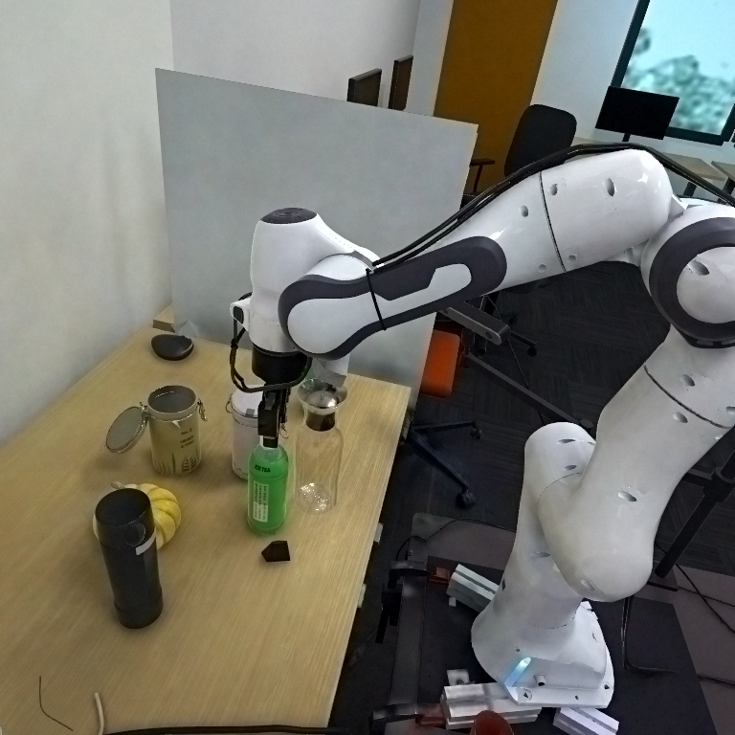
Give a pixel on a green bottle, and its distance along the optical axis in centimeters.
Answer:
(265, 516), 94.2 centimeters

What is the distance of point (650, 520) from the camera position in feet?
2.03

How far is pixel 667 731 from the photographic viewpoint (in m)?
0.85

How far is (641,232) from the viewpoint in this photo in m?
0.54

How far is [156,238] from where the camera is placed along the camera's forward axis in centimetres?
151.2

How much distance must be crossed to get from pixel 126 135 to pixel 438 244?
103.6 cm

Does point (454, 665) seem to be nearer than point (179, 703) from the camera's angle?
No

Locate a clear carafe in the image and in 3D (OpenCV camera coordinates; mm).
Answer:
(316, 437), at (-85, 117, 926)

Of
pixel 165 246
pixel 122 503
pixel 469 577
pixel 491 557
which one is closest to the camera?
pixel 122 503

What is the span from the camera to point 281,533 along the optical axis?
977 mm

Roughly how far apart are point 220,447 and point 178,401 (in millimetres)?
138

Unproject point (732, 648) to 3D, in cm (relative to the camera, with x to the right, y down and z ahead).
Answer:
(65.4, 50.3, 99.4)

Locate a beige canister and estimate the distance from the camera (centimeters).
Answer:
(177, 444), 101.3 centimeters

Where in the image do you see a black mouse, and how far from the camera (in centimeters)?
[164,344], 136.2 centimeters

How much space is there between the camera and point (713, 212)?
51.0 centimetres

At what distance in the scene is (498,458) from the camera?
2.43 meters

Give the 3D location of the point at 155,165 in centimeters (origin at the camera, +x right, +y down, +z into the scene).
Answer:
(-54.5, -52.1, 142.9)

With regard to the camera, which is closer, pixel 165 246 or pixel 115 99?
pixel 115 99

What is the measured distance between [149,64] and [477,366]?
3.414 ft

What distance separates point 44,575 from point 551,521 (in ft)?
2.48

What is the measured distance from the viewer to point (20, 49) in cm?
94.7
